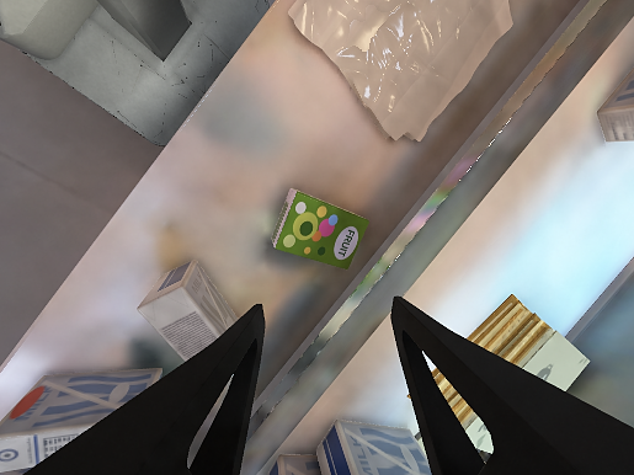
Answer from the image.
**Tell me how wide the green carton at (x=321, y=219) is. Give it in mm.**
approximately 64 mm

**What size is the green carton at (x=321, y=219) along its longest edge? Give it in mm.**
approximately 95 mm

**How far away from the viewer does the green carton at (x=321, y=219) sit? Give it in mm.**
approximately 248 mm

